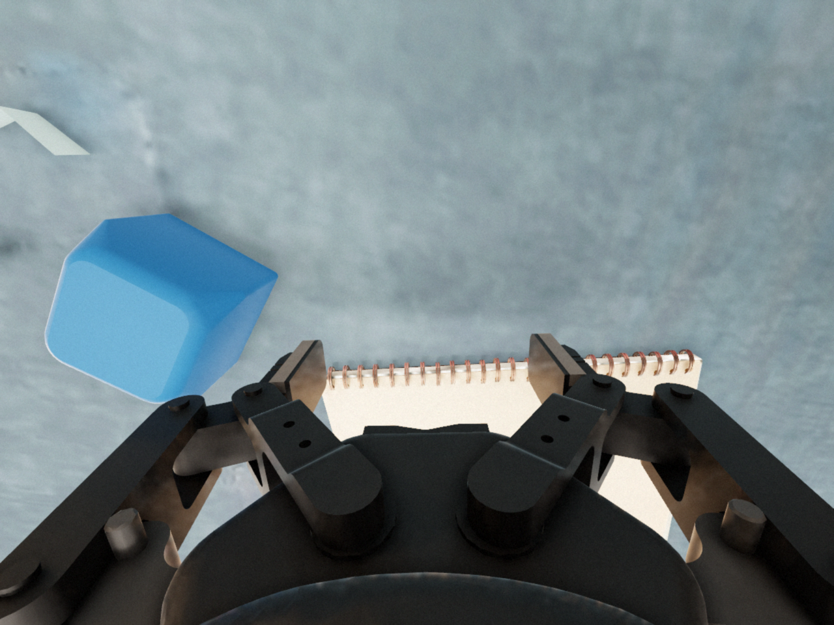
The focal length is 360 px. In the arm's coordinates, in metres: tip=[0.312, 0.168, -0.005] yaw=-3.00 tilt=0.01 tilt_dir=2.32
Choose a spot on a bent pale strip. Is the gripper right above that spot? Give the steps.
Bent pale strip: pixel (50, 137)
Where the gripper would land: (425, 317)
Offset right in the image ≈ -0.165 m
Offset up in the image ≈ 0.094 m
Image right, in the arm's axes = (cos(yaw), sin(yaw)) = (cos(-3.00), sin(-3.00)) = (-0.990, -0.141)
Image up, in the arm's axes = (-sin(yaw), cos(yaw)) = (0.141, -0.990)
Move = offset right × image right + offset up × image up = -0.165 × (-0.990, -0.141) + 0.094 × (0.141, -0.990) = (0.177, -0.070) m
New position = tip + move = (0.312, 0.168) + (0.177, -0.070) = (0.489, 0.098) m
Length of the move = √(0.177² + (-0.070)²) = 0.190 m
Lined up (within 0.02 m)? 0.190 ≥ 0.02, so no
